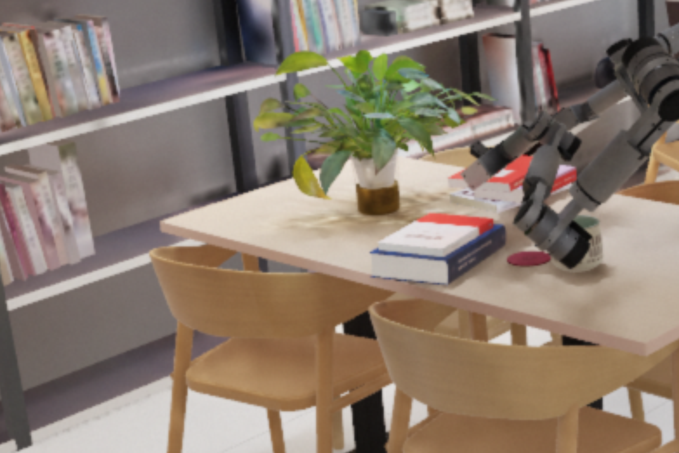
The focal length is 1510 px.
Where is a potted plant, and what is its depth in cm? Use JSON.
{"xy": [398, 75], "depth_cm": 333.7}
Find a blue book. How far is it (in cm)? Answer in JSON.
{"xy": [421, 268], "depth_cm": 293.2}
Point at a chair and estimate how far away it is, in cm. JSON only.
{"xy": [533, 439], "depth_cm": 296.3}
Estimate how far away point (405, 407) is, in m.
3.004
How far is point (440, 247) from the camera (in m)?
2.919
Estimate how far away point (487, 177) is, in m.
2.941
